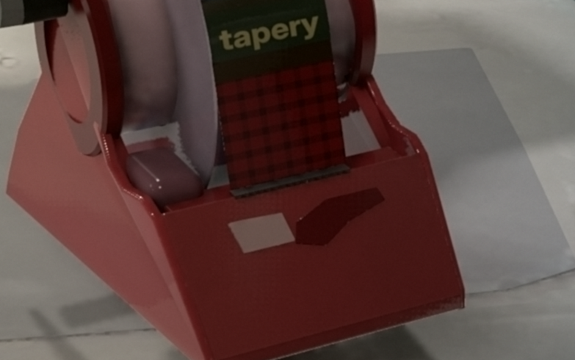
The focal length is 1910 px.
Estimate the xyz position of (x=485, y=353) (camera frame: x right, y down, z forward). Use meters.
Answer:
(0.042, 0.037, 0.408)

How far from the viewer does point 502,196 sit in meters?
0.48

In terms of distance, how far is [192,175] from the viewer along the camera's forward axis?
1.241 feet

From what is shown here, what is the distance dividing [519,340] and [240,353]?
0.07 m

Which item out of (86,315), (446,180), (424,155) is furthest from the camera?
(446,180)

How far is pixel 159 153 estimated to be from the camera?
38.7cm

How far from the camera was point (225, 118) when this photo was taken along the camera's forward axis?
0.37 metres

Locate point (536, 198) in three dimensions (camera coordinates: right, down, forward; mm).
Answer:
(62, 5, 475)

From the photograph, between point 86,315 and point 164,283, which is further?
point 86,315

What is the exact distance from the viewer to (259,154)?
1.239 feet

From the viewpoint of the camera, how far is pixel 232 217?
37.4cm

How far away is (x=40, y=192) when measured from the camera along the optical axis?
424mm

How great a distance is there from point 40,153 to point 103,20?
54 millimetres

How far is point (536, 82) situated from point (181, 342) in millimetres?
204

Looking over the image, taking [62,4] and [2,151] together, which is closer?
[62,4]

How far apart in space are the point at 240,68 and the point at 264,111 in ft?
0.03

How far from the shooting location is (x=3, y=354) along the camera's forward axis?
41.3 centimetres

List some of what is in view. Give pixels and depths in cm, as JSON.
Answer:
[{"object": "tape", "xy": [189, 103], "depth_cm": 38.6}]
